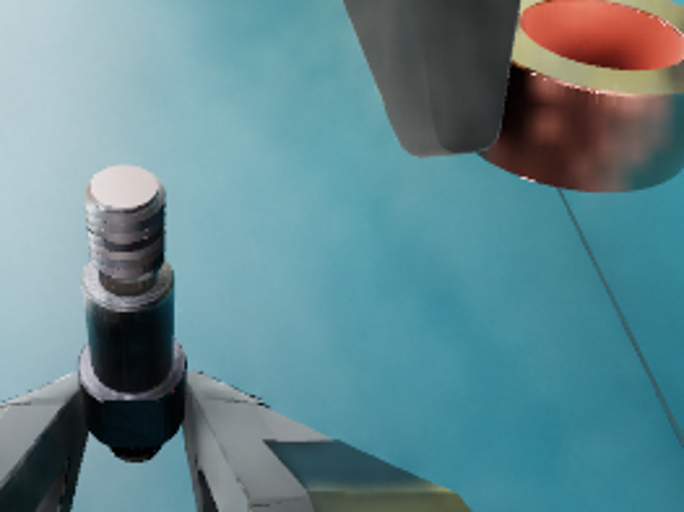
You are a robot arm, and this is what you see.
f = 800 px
1. What's the depth of the spot at pixel [498, 84] in this frame? Round it. Answer in a sentence.
By my estimate, the spot at pixel [498, 84] is 0.08 metres from the camera.
2. In this picture, how far from the camera is the stepped metal cylinder located at [136, 281]? Round it. Answer in a sentence.
The stepped metal cylinder located at [136, 281] appears at a camera distance of 0.12 metres.
3. Can you estimate how far the spot at pixel [279, 58] is from the spot at pixel [440, 313]? Round it. Answer in a sentence.
The vector from the spot at pixel [440, 313] to the spot at pixel [279, 58] has a length of 0.16 metres.
4. In this picture, how far from the camera is the spot at pixel [235, 167]? Round it. Answer in a sentence.
Looking through the camera, the spot at pixel [235, 167] is about 0.31 metres away.
5. Find the depth of the spot at pixel [66, 393]. Round it. Answer in a sentence.
The z-distance from the camera to the spot at pixel [66, 393] is 0.14 metres.
6. closer to camera: the spot at pixel [440, 313] or the spot at pixel [131, 79]? Answer in a sentence.
For the spot at pixel [440, 313] versus the spot at pixel [131, 79], closer to the camera is the spot at pixel [440, 313].
7. Which is closer: the spot at pixel [24, 185], the spot at pixel [279, 58]? Answer in a sentence.
Between the spot at pixel [24, 185] and the spot at pixel [279, 58], the one more in the foreground is the spot at pixel [24, 185].
8. In three-dimensional space, how far apart are the spot at pixel [66, 393] and the stepped metal cylinder located at [136, 281]? Round it. Answer in a sentence.
The distance of the spot at pixel [66, 393] from the stepped metal cylinder located at [136, 281] is about 0.03 metres.
